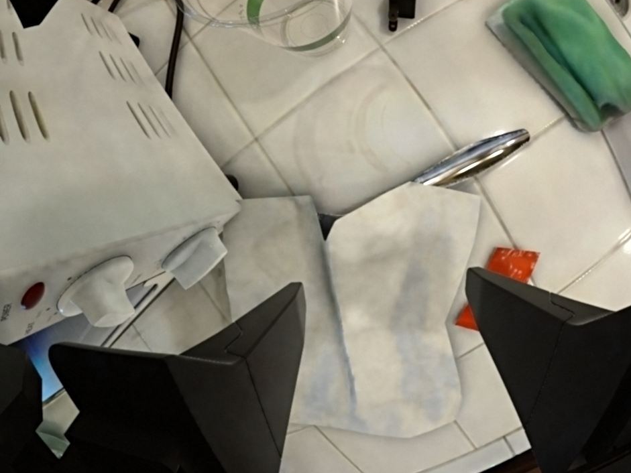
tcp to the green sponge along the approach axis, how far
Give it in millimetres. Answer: 105 millimeters
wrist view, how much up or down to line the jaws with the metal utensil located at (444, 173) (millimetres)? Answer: up: 24 millimeters
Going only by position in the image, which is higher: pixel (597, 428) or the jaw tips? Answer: the jaw tips
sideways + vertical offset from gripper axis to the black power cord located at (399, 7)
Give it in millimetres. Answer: right: 23 millimeters, up: 136 millimeters
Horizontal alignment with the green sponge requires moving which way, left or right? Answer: right
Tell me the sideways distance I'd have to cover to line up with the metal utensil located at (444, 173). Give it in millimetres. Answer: right: 50 millimeters
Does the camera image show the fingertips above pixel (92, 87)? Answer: no
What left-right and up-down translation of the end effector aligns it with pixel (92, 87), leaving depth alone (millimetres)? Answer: left: 149 millimeters, up: 85 millimeters
